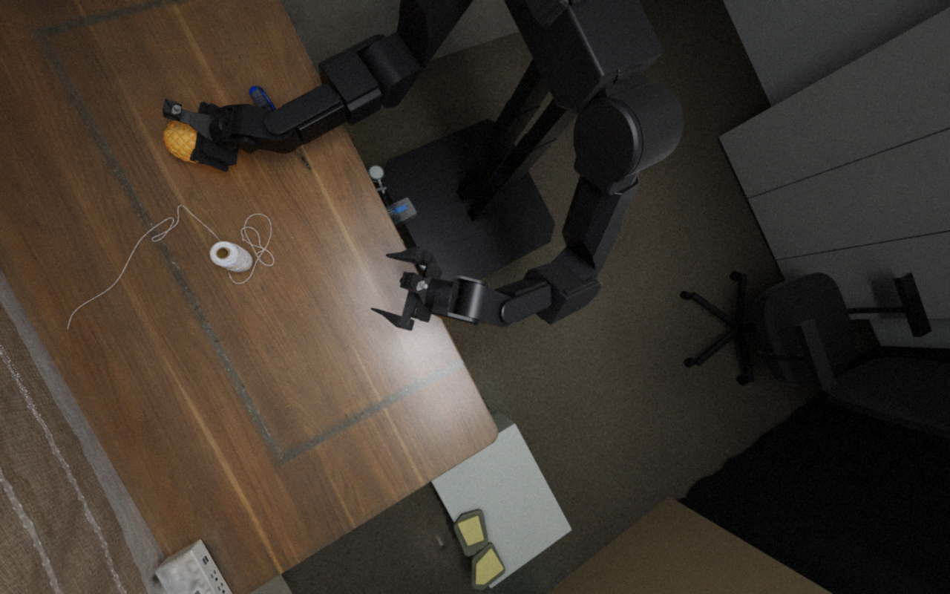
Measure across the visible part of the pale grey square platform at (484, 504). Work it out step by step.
Actual span ~ 41.0 cm
Endpoints: (453, 521), (542, 474)
Span in pixels = sqrt((542 - 453)**2 + (521 - 474)**2) = 101 px
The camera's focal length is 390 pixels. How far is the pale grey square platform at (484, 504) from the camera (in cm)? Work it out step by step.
Depth = focal length * actual span / span in pixels = 390 * 41.0 / 101 = 158.3 cm
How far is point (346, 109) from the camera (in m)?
0.778
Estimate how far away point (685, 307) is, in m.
2.160
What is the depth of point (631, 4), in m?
0.538
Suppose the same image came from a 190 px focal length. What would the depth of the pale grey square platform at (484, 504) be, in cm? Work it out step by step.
Depth = focal length * actual span / span in pixels = 190 * 41.0 / 101 = 77.1 cm
